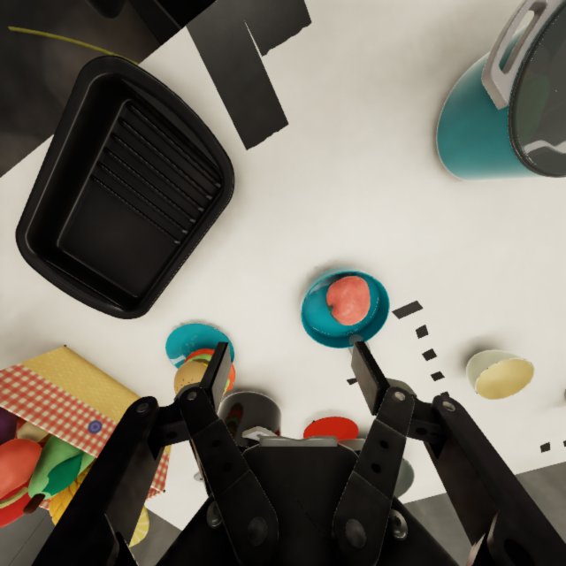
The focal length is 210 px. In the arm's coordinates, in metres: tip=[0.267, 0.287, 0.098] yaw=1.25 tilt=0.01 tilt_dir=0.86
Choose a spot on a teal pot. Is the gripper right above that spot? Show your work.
Teal pot: pixel (475, 158)
Going straight down, the gripper lands at: (286, 278)
Offset right in the image ≈ 0.164 m
Offset up in the image ≈ 0.132 m
Image right, in the arm's axes = (cos(yaw), sin(yaw)) = (cos(1.25), sin(1.25)) = (0.315, 0.949)
Image up, in the arm's axes = (-sin(yaw), cos(yaw)) = (-0.949, 0.315)
Move = offset right · image right + offset up · image up = 0.164 · (0.315, 0.949) + 0.132 · (-0.949, 0.315) = (-0.074, 0.197) m
Target = tip + move = (0.267, 0.287) + (-0.074, 0.197) = (0.193, 0.484) m
Distance to move = √((-0.074)² + 0.197²) = 0.210 m
Lined up (within 0.02 m)? 0.210 ≥ 0.02, so no
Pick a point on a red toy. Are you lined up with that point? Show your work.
Red toy: pixel (342, 292)
Going straight down, the gripper lands at: (286, 278)
Offset right in the image ≈ 0.062 m
Offset up in the image ≈ 0.002 m
Image right, in the arm's axes = (cos(yaw), sin(yaw)) = (cos(1.25), sin(1.25)) = (0.315, 0.949)
Image up, in the arm's axes = (-sin(yaw), cos(yaw)) = (-0.949, 0.315)
Move = offset right · image right + offset up · image up = 0.062 · (0.315, 0.949) + 0.002 · (-0.949, 0.315) = (0.018, 0.059) m
Target = tip + move = (0.267, 0.287) + (0.018, 0.059) = (0.285, 0.346) m
Distance to move = √(0.018² + 0.059²) = 0.062 m
Lined up (within 0.02 m)? 0.062 ≥ 0.02, so no
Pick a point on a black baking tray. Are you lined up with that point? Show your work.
Black baking tray: pixel (158, 194)
Going straight down, the gripper lands at: (286, 278)
Offset right in the image ≈ -0.144 m
Offset up in the image ≈ 0.105 m
Image right, in the arm's axes = (cos(yaw), sin(yaw)) = (cos(1.25), sin(1.25)) = (0.315, 0.949)
Image up, in the arm's axes = (-sin(yaw), cos(yaw)) = (-0.949, 0.315)
Move = offset right · image right + offset up · image up = -0.144 · (0.315, 0.949) + 0.105 · (-0.949, 0.315) = (-0.145, -0.104) m
Target = tip + move = (0.267, 0.287) + (-0.145, -0.104) = (0.122, 0.183) m
Distance to move = √((-0.145)² + (-0.104)²) = 0.178 m
Lined up (within 0.02 m)? 0.178 ≥ 0.02, so no
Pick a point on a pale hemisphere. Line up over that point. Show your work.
Pale hemisphere: pixel (492, 376)
Going straight down, the gripper lands at: (286, 278)
Offset right in the image ≈ 0.327 m
Offset up in the image ≈ -0.162 m
Image right, in the arm's axes = (cos(yaw), sin(yaw)) = (cos(1.25), sin(1.25)) = (0.315, 0.949)
Image up, in the arm's axes = (-sin(yaw), cos(yaw)) = (-0.949, 0.315)
Move = offset right · image right + offset up · image up = 0.327 · (0.315, 0.949) + (-0.162) · (-0.949, 0.315) = (0.257, 0.259) m
Target = tip + move = (0.267, 0.287) + (0.257, 0.259) = (0.524, 0.546) m
Distance to move = √(0.257² + 0.259²) = 0.365 m
Lined up to begin with (within 0.02 m)? 0.365 ≥ 0.02, so no
